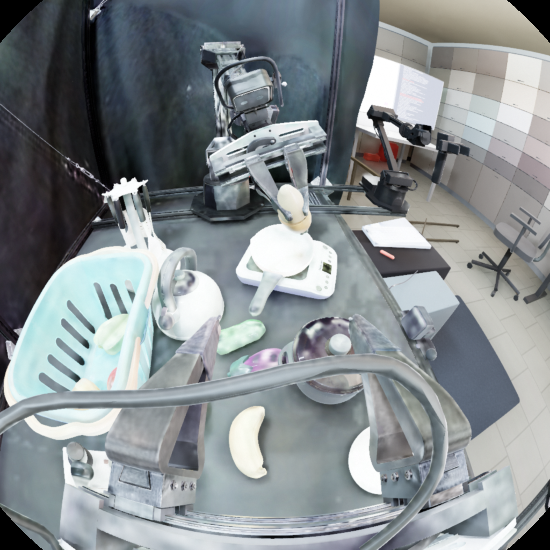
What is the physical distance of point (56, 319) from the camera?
0.850ft

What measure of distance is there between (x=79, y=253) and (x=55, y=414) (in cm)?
51.8

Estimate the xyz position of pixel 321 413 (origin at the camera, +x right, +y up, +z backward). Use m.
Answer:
(0.063, -0.185, -0.292)

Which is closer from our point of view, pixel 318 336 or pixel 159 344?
pixel 318 336

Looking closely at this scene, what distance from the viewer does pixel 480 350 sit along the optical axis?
45.87 inches

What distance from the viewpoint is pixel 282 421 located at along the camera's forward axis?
0.926ft

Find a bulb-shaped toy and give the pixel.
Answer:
(288, 200)

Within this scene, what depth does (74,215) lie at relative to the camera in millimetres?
523

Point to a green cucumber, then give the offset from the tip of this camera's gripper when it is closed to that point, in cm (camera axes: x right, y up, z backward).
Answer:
(239,338), offset (-5.5, -6.7, -21.9)

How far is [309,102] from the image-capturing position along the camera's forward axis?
0.638m

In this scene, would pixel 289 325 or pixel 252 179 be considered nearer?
pixel 252 179

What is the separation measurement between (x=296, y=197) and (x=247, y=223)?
0.388 metres

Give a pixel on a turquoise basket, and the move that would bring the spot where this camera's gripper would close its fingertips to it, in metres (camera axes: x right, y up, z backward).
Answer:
[146,274], offset (-0.166, 0.024, -0.157)

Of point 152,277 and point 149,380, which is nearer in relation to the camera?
point 149,380

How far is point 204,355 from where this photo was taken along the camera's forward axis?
0.324 ft

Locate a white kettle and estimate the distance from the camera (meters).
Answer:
(176, 313), 0.334 meters

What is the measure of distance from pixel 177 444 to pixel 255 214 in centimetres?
62.6

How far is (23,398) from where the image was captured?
136 millimetres

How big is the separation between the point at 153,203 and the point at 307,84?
61.2 cm

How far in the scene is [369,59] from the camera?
22.54 inches

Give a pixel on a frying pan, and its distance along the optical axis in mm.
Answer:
(295, 249), 472 mm

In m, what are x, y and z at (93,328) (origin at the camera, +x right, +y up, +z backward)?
(-0.328, -0.098, -0.358)

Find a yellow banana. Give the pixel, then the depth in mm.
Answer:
[244,454], 222 mm
